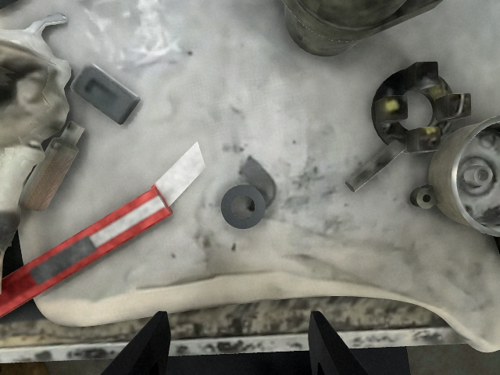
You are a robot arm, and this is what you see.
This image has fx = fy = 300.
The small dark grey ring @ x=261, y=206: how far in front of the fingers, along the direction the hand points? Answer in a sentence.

Along where the gripper points, the separation between its tips and the small dark grey ring @ x=261, y=206 is 7.9 cm.

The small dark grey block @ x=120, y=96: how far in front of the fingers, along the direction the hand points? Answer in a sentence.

Along where the gripper points, the separation between its tips and the small dark grey block @ x=120, y=96 is 11.2 cm.

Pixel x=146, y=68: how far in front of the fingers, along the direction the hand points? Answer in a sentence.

Along where the gripper points, the separation between its tips and pixel x=146, y=68 is 12.9 cm.

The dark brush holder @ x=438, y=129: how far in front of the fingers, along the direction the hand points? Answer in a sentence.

Along where the gripper points, the separation between its tips and the dark brush holder @ x=438, y=129 is 10.1 cm.

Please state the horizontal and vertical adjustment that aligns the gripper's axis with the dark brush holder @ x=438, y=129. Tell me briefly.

Shift 11.5 cm to the right and 4.0 cm up.

